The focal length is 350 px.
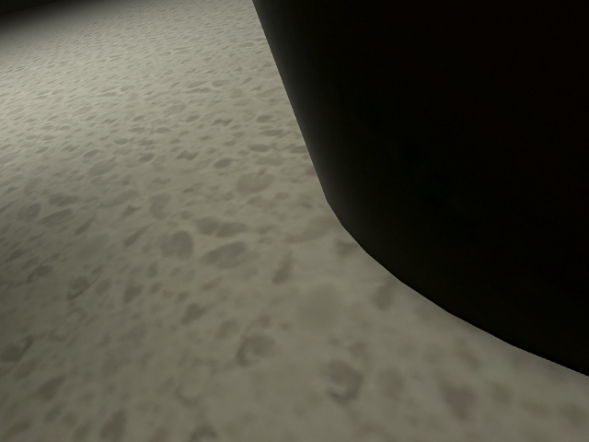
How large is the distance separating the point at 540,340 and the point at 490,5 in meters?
0.117

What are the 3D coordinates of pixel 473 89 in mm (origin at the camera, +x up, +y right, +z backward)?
(29, 39, -77)

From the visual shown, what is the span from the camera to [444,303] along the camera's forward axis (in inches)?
6.02

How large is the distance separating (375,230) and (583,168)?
9.3cm

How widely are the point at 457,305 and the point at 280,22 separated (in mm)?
130

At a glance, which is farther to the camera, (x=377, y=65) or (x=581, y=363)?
(x=581, y=363)

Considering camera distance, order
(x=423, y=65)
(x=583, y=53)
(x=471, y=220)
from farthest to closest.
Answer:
(x=471, y=220) → (x=423, y=65) → (x=583, y=53)

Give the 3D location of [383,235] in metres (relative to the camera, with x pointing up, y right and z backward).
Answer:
(-0.006, 0.040, -0.157)

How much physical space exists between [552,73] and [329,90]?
0.068 meters

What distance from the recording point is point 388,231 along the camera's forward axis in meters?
0.149

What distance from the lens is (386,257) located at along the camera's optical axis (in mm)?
169

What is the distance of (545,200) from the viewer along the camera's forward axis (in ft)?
0.276

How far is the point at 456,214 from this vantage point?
0.354ft

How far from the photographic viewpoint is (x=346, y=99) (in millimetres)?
114

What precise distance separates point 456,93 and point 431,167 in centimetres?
2.6

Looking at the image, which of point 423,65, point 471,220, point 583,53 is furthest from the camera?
point 471,220

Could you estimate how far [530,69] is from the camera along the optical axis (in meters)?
0.066

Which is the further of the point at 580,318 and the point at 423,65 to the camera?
the point at 580,318

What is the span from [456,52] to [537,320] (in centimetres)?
9.7

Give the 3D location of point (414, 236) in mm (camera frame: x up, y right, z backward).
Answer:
(-6, 46, -135)

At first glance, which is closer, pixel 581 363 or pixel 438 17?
pixel 438 17

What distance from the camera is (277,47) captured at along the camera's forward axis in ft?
0.474

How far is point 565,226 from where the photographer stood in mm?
86
